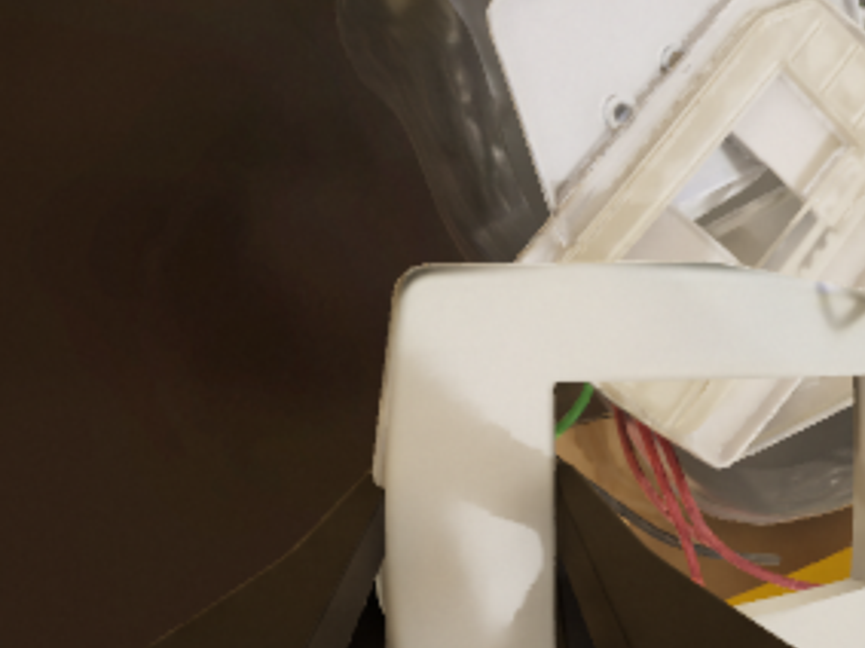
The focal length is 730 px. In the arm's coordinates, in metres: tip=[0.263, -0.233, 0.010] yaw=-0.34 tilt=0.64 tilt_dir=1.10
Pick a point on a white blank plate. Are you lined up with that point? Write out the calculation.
White blank plate: pixel (563, 65)
Going straight down, the gripper lands at: (441, 454)
Offset right in the picture ≈ 0.026 m
Offset up in the picture ≈ 0.096 m
Picture right, in the arm's axes = (cos(yaw), sin(yaw)) = (cos(-0.34), sin(-0.34)) = (0.943, -0.333)
Picture up, in the arm's axes = (-sin(yaw), cos(yaw)) = (0.333, 0.943)
Move = offset right × picture right + offset up × picture up = 0.026 × (0.943, -0.333) + 0.096 × (0.333, 0.943) = (0.056, 0.082) m
Target = tip + move = (0.263, -0.233) + (0.056, 0.082) = (0.319, -0.151) m
Length of the move = √(0.056² + 0.082²) = 0.099 m
Lined up (within 0.02 m)? 0.099 ≥ 0.02, so no
